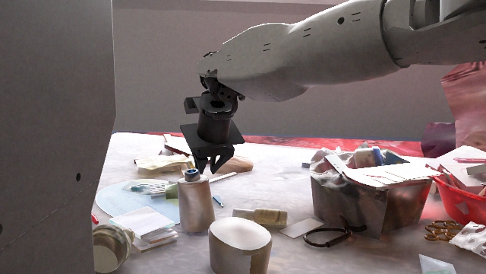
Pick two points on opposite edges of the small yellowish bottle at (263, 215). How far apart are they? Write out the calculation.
Real span ~ 9.9 cm
Endpoints: (232, 213), (287, 218)
Span in the image = sqrt((287 - 232)**2 + (218 - 213)**2) = 55 px
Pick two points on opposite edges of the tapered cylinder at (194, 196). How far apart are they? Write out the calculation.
Real span ~ 10.6 cm
Endpoints: (192, 169), (198, 231)
Span in the image = sqrt((198 - 192)**2 + (231 - 169)**2) = 62 px
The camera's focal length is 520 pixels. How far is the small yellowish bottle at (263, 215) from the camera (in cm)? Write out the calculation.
Distance = focal length * real span / span in the image = 520 * 9.9 / 55 = 93.6 cm
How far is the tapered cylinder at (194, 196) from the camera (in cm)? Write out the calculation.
Distance = focal length * real span / span in the image = 520 * 10.6 / 62 = 88.9 cm
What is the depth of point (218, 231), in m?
0.746
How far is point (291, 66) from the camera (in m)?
0.702
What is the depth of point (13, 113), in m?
0.353
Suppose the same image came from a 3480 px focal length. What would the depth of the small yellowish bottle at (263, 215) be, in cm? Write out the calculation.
Distance = focal length * real span / span in the image = 3480 * 9.9 / 55 = 626.4 cm
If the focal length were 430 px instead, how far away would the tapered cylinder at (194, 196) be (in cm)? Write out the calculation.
Distance = focal length * real span / span in the image = 430 * 10.6 / 62 = 73.5 cm
